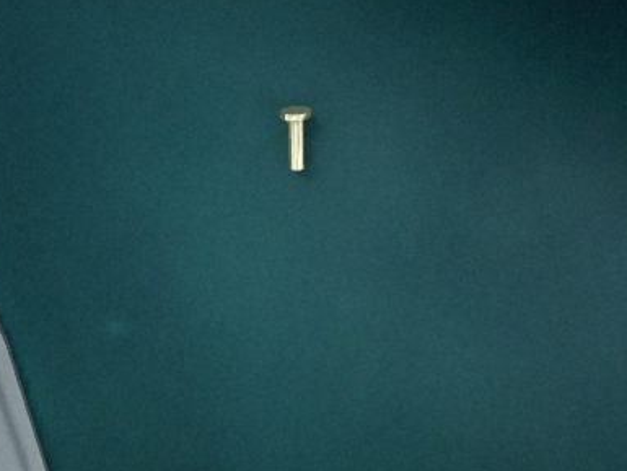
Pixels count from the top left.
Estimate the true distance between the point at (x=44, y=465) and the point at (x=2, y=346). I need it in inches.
0.9 inches.
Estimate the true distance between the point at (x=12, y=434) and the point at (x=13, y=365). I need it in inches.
0.5 inches.
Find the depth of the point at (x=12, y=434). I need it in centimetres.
13.0 centimetres.
